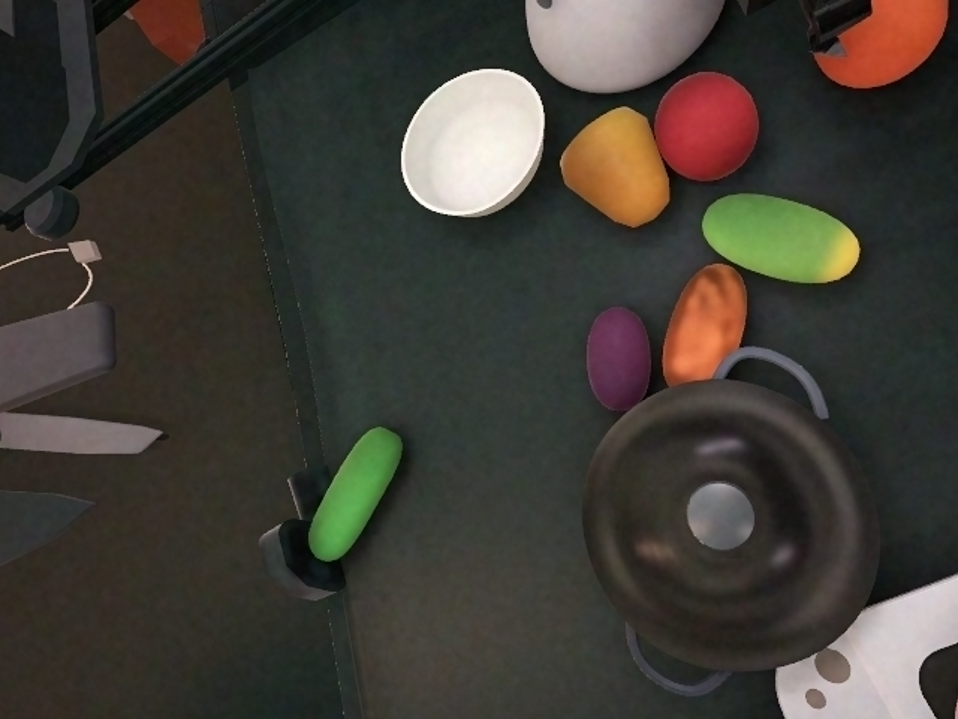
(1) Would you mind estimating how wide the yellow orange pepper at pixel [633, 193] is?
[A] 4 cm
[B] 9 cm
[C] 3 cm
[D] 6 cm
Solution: D
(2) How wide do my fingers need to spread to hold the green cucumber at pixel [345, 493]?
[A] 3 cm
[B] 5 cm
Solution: A
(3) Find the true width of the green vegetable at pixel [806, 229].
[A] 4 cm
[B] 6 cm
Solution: A
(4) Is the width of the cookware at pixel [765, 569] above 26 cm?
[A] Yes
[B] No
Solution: B
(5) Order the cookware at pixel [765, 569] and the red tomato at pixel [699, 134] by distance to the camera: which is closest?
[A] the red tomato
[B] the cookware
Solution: B
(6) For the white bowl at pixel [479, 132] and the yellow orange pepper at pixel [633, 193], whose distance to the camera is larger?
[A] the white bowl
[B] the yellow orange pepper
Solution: A
